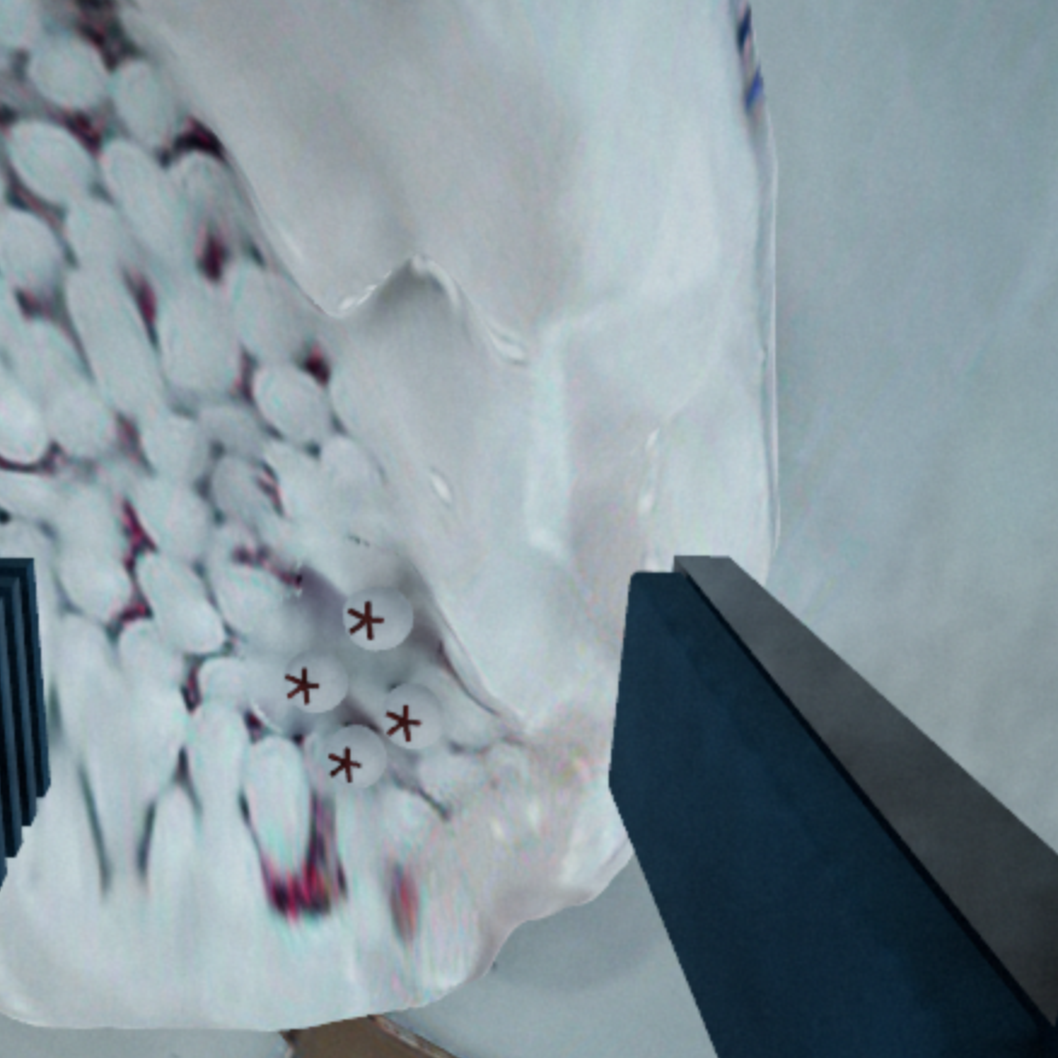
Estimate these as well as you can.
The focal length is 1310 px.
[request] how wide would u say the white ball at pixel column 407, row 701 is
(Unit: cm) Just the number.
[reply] 1.4
